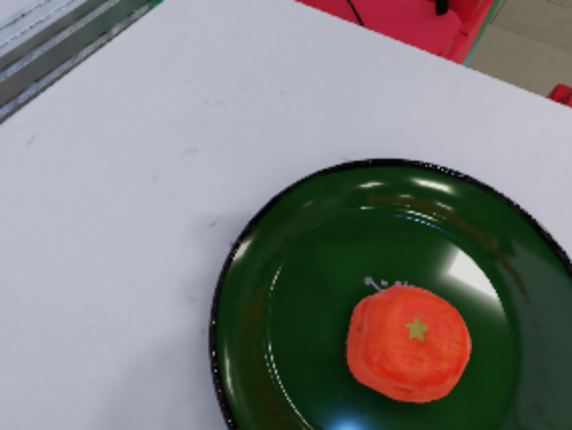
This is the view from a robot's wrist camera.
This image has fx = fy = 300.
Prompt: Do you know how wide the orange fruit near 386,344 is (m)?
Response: 0.065 m

